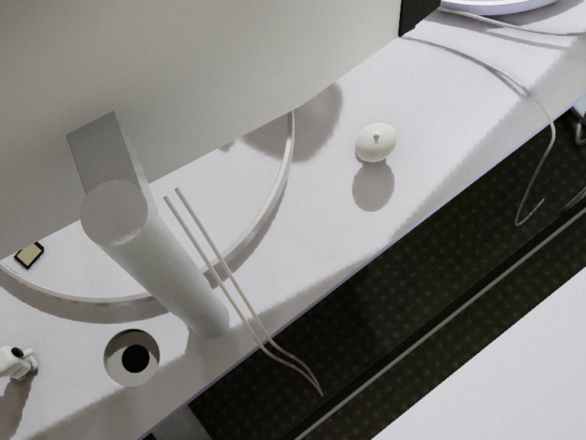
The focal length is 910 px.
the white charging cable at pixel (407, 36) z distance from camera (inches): 43.4
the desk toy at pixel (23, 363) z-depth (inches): 39.1
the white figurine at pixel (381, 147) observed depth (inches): 39.7
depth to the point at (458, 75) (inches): 42.7
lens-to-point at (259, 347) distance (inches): 40.5
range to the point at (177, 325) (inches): 40.7
